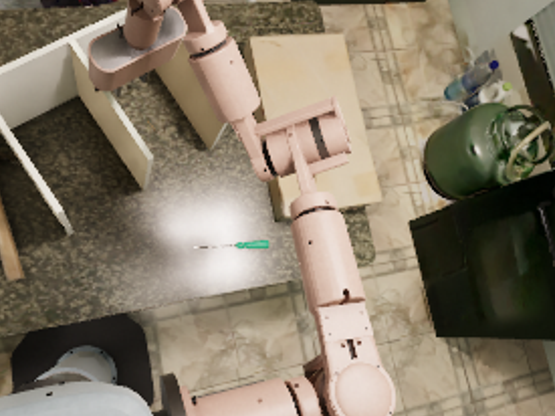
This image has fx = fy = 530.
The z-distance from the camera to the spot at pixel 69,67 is 4ft.
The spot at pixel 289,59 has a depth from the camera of 4ft.
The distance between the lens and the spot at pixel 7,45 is 4ft.
